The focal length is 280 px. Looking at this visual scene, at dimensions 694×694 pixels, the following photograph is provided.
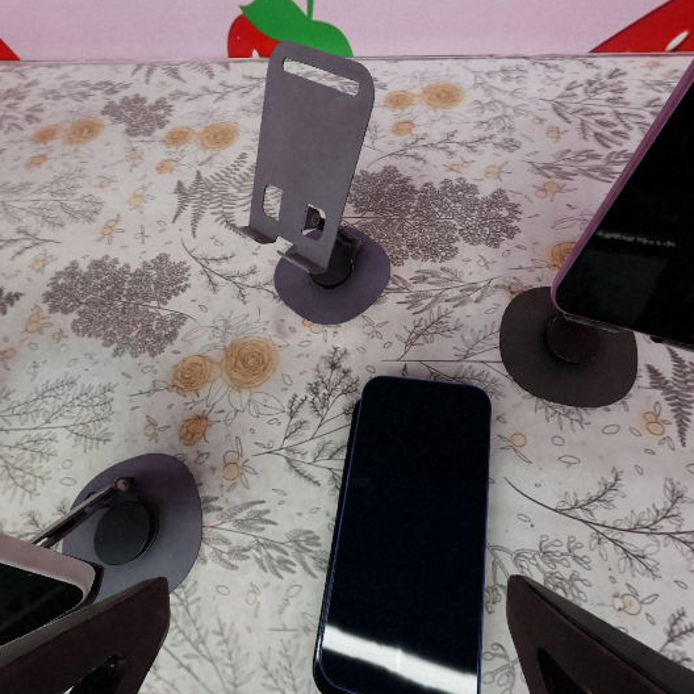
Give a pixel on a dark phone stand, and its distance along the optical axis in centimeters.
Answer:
(586, 367), 16.4 centimeters

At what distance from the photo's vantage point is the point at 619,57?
0.902 feet

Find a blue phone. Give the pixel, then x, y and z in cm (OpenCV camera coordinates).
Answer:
(417, 643), at (3.2, 13.3, 10.9)

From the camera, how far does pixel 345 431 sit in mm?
172

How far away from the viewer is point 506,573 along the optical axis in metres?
0.129

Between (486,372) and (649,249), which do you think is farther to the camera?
(486,372)

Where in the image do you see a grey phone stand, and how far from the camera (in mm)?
(310, 154), 145 mm

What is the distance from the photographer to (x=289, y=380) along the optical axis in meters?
0.191

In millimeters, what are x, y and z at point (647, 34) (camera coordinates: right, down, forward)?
(300, -302, 289)

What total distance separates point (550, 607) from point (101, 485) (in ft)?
0.769

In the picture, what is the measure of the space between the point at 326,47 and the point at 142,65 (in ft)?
0.678

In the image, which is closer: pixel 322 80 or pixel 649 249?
pixel 649 249

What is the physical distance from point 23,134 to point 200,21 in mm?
223

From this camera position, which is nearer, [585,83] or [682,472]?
[682,472]

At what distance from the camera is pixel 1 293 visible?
25.8cm

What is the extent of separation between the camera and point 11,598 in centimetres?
9.3

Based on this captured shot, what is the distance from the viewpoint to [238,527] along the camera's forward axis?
158mm

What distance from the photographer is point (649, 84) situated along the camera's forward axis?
256mm

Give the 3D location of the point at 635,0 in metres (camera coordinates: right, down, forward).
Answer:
(0.270, -0.313, 0.275)

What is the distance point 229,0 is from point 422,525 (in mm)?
516
